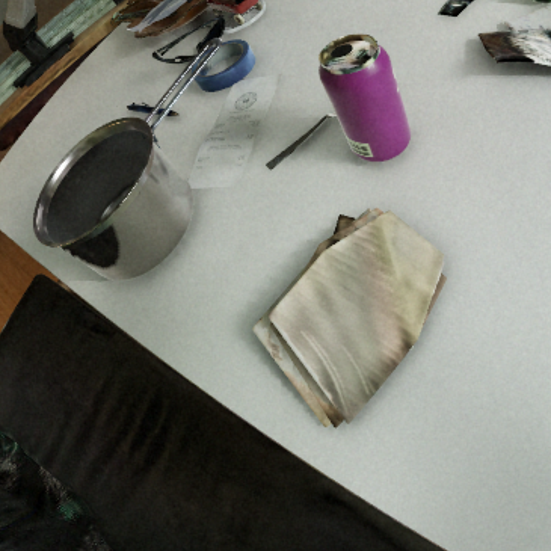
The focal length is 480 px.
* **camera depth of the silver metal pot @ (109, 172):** 57.9 cm
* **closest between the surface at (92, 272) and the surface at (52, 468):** the surface at (92, 272)
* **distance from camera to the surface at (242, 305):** 45.4 cm
